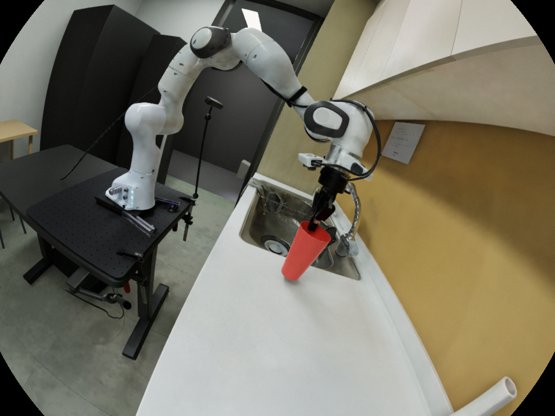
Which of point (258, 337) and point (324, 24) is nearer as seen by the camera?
point (258, 337)

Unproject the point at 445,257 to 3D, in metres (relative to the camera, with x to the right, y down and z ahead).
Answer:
(0.490, 0.145, 0.485)

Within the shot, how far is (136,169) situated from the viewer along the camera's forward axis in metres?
0.65

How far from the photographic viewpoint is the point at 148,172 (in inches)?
26.51

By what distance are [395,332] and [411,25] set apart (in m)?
1.02

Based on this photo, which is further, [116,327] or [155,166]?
[116,327]

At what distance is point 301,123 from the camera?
144.0cm

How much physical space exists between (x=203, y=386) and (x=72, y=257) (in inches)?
21.26

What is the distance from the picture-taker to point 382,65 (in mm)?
617

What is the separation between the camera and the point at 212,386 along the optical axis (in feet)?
0.82

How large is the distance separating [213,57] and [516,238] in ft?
2.97

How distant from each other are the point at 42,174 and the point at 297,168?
1.62 metres

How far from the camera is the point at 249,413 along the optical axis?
225 millimetres

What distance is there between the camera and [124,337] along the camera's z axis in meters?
0.83

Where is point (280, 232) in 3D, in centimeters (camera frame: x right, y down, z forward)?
(1.8, 14.9, 132.5)

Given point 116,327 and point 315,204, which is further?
point 116,327

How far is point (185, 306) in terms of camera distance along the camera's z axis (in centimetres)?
37.4
